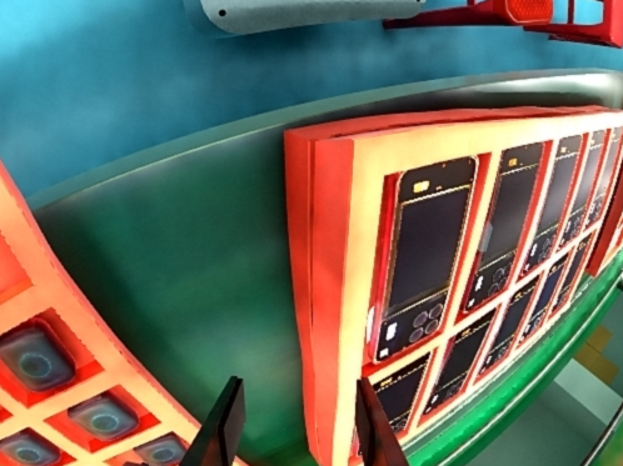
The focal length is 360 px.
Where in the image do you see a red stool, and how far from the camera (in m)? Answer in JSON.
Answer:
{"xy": [577, 33], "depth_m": 1.115}

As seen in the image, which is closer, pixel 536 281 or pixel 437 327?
pixel 437 327

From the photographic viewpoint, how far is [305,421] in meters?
0.354

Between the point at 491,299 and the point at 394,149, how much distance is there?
248mm

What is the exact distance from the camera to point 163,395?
0.208 meters

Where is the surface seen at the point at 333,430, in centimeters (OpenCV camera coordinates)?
(2.0, 17.3, 28.3)

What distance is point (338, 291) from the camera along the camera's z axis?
0.202 m

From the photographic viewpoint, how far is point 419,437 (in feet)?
1.906

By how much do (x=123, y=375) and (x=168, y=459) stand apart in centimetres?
11.5

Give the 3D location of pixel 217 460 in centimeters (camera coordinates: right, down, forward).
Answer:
(-4.1, 9.8, 13.1)

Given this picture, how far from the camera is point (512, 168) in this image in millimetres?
248

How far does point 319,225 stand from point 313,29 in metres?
0.923

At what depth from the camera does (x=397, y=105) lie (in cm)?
23.0

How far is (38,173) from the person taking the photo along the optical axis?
71.7 centimetres

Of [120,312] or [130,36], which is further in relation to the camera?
[130,36]

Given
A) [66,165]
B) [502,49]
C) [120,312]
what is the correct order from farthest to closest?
[502,49] → [66,165] → [120,312]

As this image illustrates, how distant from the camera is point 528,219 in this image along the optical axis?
306mm

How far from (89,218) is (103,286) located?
4.4cm
